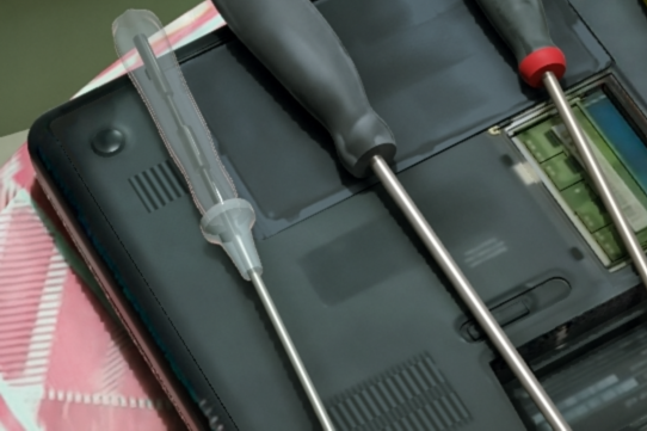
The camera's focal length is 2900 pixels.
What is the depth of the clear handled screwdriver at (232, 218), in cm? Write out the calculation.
Real size ≈ 1.9 cm
Opposite edges: (203, 233), (253, 209)
Apparent size = √((253 - 203)² + (233 - 209)²) = 55 px
Distance = focal length × real size / apparent size = 2900 × 1.9 / 55 = 100.2 cm
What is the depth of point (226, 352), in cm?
99.2
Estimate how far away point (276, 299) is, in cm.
100.4
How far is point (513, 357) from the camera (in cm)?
97.8
